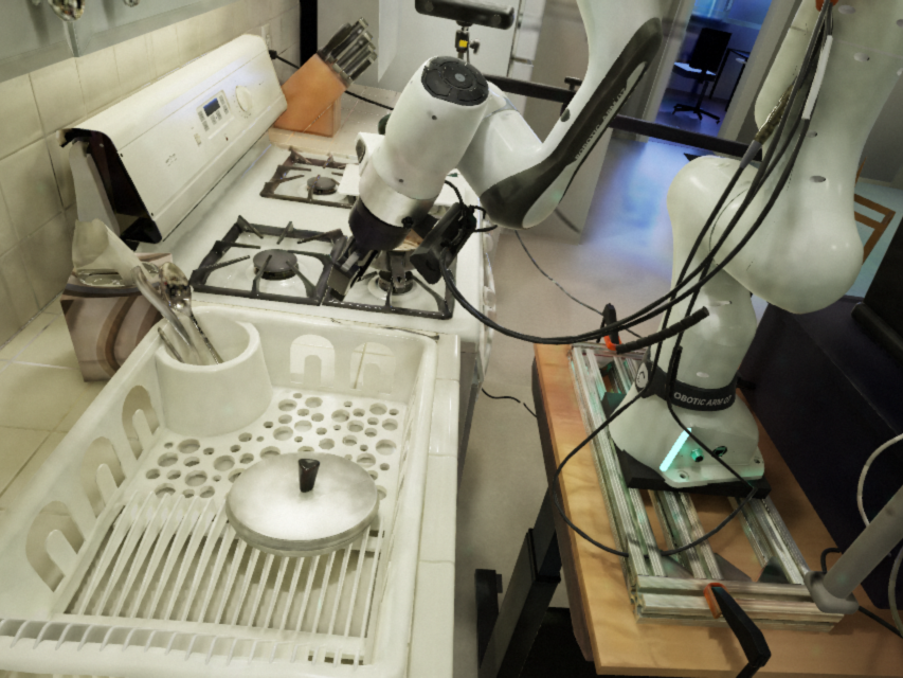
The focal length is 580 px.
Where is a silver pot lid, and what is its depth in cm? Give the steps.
Position in the image: (273, 503)
Edge pixels: (225, 504), (379, 504)
Span in pixels = 379 − 225 = 154 px
Actual span ≈ 15.3 cm
Depth = focal length × actual span / span in pixels = 580 × 15.3 / 154 = 57.6 cm
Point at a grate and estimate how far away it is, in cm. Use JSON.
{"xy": [237, 229], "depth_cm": 116.7}
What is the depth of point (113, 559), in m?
0.580
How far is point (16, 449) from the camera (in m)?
0.660
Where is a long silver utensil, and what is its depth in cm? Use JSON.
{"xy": [175, 323], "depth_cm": 71.2}
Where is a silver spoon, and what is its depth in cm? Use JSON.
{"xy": [169, 272], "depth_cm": 71.5}
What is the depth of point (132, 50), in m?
1.004
